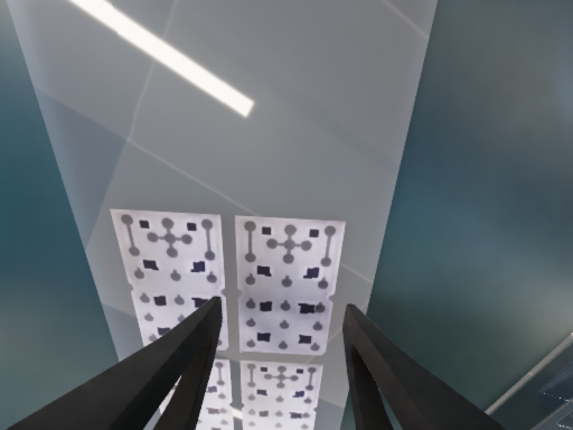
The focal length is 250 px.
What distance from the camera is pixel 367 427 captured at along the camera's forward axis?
78 millimetres

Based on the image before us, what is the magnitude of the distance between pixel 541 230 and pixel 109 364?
0.224 m

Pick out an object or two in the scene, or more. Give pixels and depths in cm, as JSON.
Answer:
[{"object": "white dotted tile", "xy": [294, 265], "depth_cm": 10.9}]

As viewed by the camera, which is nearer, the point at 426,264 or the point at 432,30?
the point at 432,30

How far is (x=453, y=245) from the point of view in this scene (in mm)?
108

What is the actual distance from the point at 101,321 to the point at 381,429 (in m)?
0.136

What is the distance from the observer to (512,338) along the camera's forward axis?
129mm

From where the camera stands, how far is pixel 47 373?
148mm

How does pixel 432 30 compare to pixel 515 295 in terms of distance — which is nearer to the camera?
pixel 432 30

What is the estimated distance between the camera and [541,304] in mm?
120

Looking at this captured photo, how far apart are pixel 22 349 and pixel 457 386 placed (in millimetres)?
245

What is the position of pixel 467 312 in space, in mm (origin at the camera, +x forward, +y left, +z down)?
(123, -88, 48)

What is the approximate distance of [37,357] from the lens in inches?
5.62

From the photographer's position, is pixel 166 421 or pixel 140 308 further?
pixel 140 308

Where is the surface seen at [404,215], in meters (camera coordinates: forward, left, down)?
(0.103, -0.048, 0.000)

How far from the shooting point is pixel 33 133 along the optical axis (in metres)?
0.094

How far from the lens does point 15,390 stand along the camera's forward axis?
0.155 meters

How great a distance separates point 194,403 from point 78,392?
0.042m
